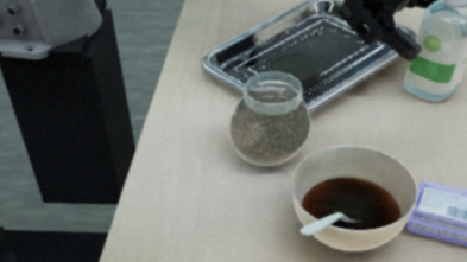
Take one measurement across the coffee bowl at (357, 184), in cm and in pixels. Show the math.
Actual span ≈ 11.8 cm
Edges: (294, 168), (406, 223)
Span in the image = √((406 − 294)² + (223 − 168)²) = 125 px
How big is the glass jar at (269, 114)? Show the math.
Actual span ≈ 10.2 cm
Edges: (269, 72), (269, 165)
Span in the image = 165 − 72 = 93 px
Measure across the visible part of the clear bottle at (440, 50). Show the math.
Actual span ≈ 12.2 cm
Edges: (423, 98), (457, 4)
Span in the image = √((457 − 423)² + (98 − 4)²) = 100 px
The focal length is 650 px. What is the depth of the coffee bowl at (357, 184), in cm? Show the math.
Distance = focal length × actual span ÷ span in the image = 650 × 11.8 ÷ 125 = 61.4 cm
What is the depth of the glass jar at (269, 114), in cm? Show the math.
Distance = focal length × actual span ÷ span in the image = 650 × 10.2 ÷ 93 = 71.3 cm
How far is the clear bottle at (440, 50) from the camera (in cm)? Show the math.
Distance = focal length × actual span ÷ span in the image = 650 × 12.2 ÷ 100 = 79.3 cm
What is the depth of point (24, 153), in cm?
188.4
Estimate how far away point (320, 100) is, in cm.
78.9
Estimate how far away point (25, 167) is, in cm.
183.7
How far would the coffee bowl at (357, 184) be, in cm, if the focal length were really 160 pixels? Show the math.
Distance = focal length × actual span ÷ span in the image = 160 × 11.8 ÷ 125 = 15.1 cm
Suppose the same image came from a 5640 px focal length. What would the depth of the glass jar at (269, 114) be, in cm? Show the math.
Distance = focal length × actual span ÷ span in the image = 5640 × 10.2 ÷ 93 = 618.6 cm
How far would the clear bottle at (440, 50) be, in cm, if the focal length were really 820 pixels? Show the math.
Distance = focal length × actual span ÷ span in the image = 820 × 12.2 ÷ 100 = 100.0 cm
